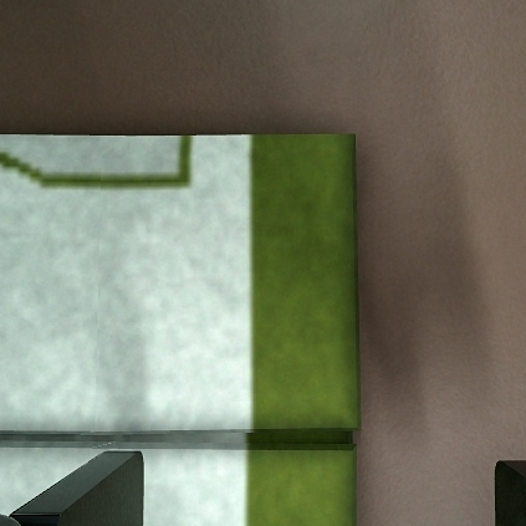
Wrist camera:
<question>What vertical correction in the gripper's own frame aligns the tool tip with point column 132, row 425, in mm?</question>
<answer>Shift 11 mm up.</answer>
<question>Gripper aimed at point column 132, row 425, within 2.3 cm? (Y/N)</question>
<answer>N.</answer>
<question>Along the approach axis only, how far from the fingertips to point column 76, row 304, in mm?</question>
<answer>Point column 76, row 304 is 29 mm ahead.</answer>
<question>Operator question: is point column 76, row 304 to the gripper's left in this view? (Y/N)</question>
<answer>Y.</answer>
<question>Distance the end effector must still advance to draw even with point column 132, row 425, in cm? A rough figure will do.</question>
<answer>3 cm or so.</answer>
